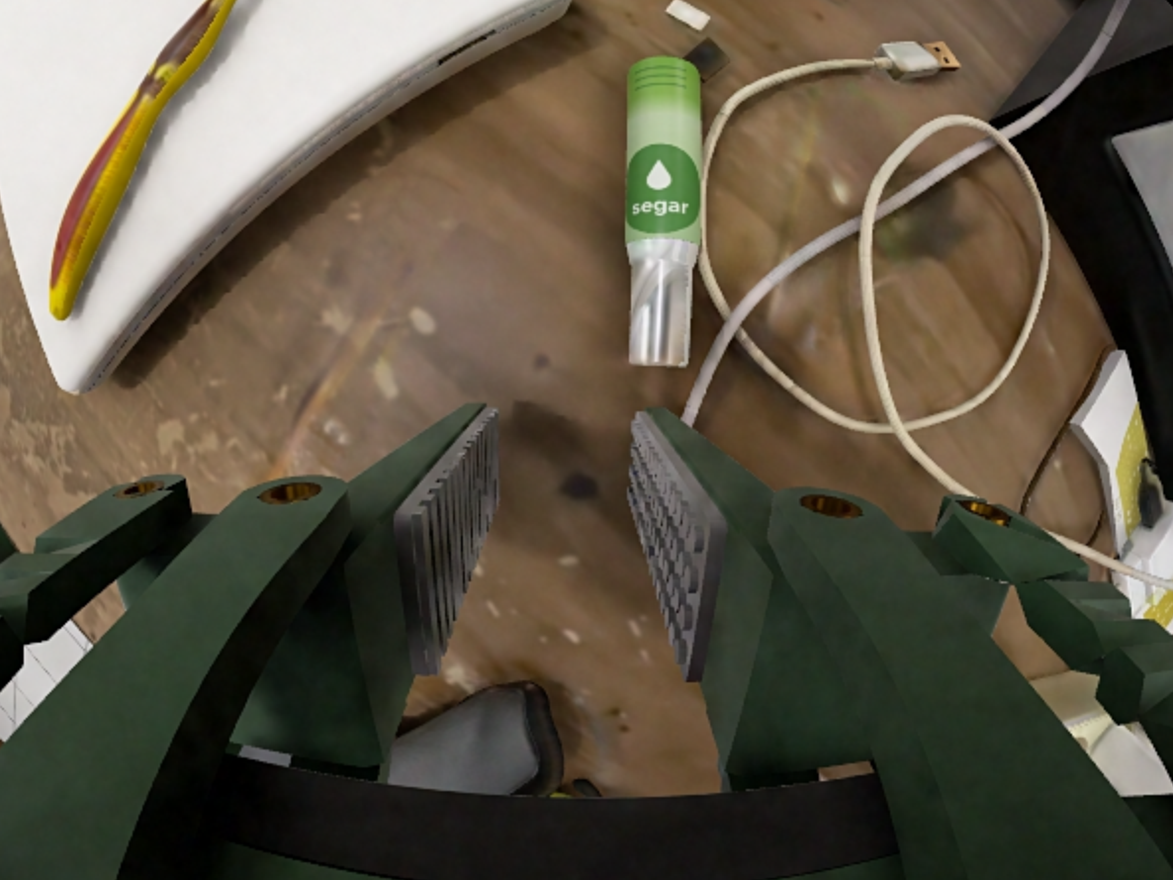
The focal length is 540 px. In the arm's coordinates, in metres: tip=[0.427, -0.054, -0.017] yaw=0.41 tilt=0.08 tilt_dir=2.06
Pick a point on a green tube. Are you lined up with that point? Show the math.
Green tube: at (677, 194)
Spot straight below the gripper: (565, 438)
Offset right in the picture ~ 0.025 m
Offset up in the picture ~ 0.063 m
Picture right, in the arm's axes = (cos(yaw), sin(yaw)) = (cos(0.41), sin(0.41)) = (0.917, 0.399)
Picture up, in the arm's axes = (-sin(yaw), cos(yaw)) = (-0.399, 0.917)
Move = offset right * picture right + offset up * picture up = 0.025 * (0.917, 0.399) + 0.063 * (-0.399, 0.917) = (-0.002, 0.068) m
Goal = tip + move = (0.427, -0.054) + (-0.002, 0.068) = (0.425, 0.014) m
Length of the move = sqrt((-0.002)**2 + 0.068**2) = 0.068 m
Lined up (within 0.02 m)? 0.068 >= 0.02, so no
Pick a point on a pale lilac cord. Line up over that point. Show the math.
Pale lilac cord: at (810, 254)
Spot straight below the gripper: (565, 438)
Offset right in the picture ~ 0.062 m
Offset up in the picture ~ 0.054 m
Picture right, in the arm's axes = (cos(yaw), sin(yaw)) = (cos(0.41), sin(0.41)) = (0.917, 0.399)
Picture up, in the arm's axes = (-sin(yaw), cos(yaw)) = (-0.399, 0.917)
Move = offset right * picture right + offset up * picture up = 0.062 * (0.917, 0.399) + 0.054 * (-0.399, 0.917) = (0.035, 0.074) m
Goal = tip + move = (0.427, -0.054) + (0.035, 0.074) = (0.462, 0.020) m
Length of the move = sqrt(0.035**2 + 0.074**2) = 0.082 m
Lined up before moving (within 0.02 m)? 0.082 >= 0.02, so no
